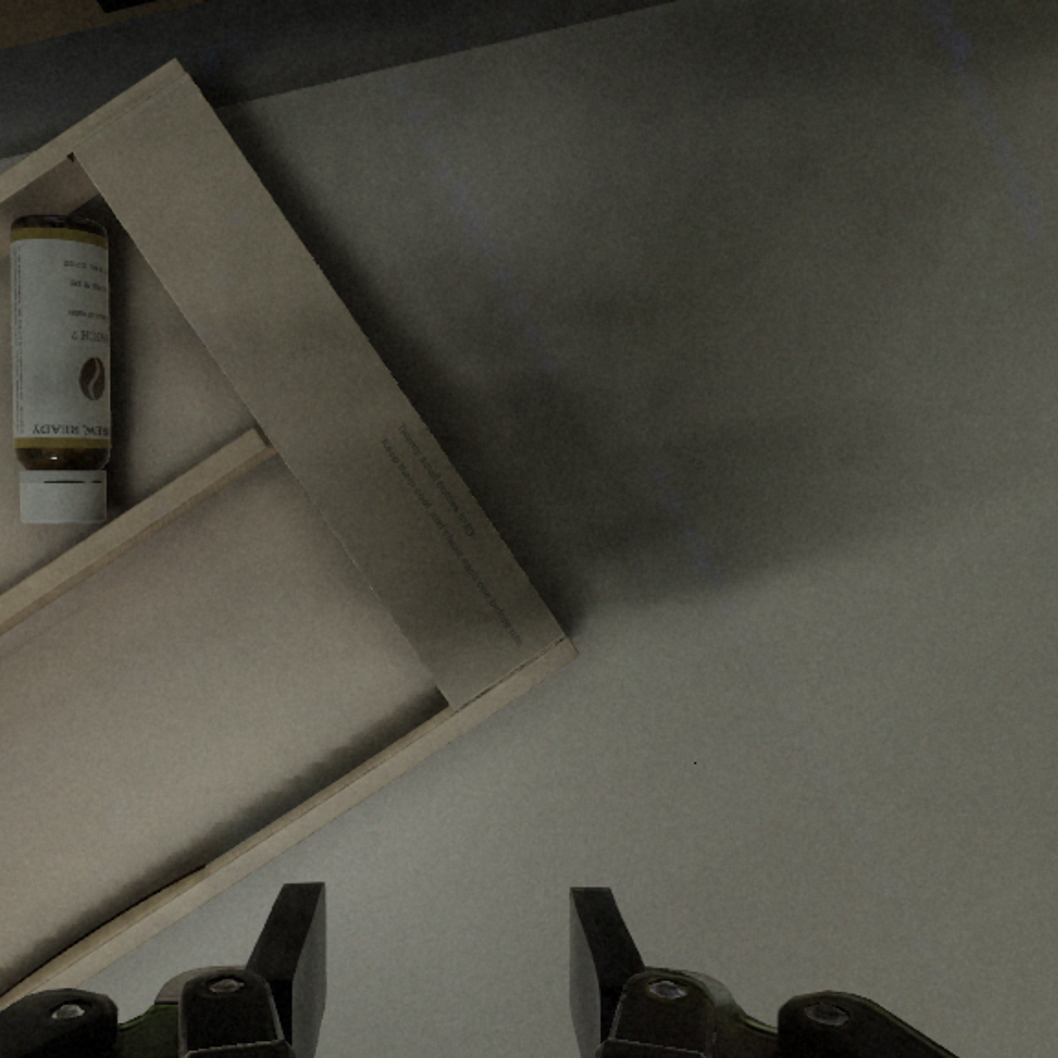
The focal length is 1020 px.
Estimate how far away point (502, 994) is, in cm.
29.7
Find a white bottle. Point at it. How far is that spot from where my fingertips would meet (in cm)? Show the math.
Where the fingertips would meet: pixel (446, 936), depth ≈ 17.7 cm
White bottle: pixel (57, 254), depth ≈ 25.6 cm
Ahead = object depth − fingertip depth = 25.6 − 17.7 = 7.9 cm
Right of the fingertips ≈ -9.7 cm
Down from the fingertips ≈ -14.0 cm
Straight-line distance = √(ahead² + right² + down²) = √(7.9² + (-9.7)² + (-14.0)²) = 18.8 cm
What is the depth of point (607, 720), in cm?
29.4
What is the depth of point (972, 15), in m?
0.29
